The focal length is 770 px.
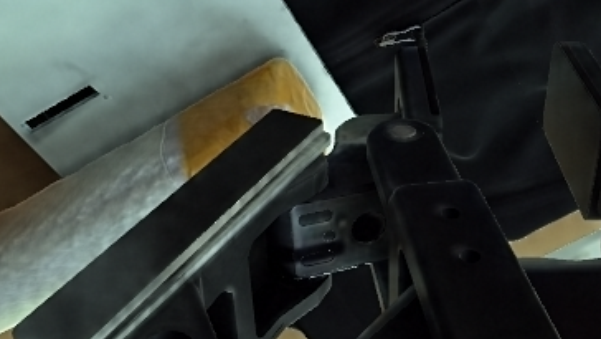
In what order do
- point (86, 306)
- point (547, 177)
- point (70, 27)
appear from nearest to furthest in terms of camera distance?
point (86, 306) → point (70, 27) → point (547, 177)

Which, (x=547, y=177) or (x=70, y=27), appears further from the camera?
(x=547, y=177)

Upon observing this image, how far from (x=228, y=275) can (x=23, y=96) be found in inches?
16.90

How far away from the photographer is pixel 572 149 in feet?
0.486

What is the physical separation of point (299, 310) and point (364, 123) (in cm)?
3.6

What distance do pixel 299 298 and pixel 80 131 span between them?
1.371 ft

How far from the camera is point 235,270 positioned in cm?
10.6

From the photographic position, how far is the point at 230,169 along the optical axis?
0.357ft

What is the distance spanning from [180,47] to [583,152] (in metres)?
0.369

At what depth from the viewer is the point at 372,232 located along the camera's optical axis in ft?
0.412

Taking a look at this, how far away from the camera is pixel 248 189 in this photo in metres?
0.105

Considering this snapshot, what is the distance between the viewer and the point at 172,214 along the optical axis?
10.0cm

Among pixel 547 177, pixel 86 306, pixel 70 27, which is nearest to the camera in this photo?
pixel 86 306

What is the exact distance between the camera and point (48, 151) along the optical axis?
523mm

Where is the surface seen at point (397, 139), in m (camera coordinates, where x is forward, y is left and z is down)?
(0.121, -0.015, -0.005)

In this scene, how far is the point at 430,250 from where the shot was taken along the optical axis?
0.090 meters

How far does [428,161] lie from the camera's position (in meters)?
0.115

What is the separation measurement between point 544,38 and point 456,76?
6.2 cm

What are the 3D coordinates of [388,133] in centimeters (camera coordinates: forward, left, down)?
(12.3, -1.4, -0.6)

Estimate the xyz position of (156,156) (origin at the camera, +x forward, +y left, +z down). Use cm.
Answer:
(47.3, 8.8, -0.8)

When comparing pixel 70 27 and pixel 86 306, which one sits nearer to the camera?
pixel 86 306
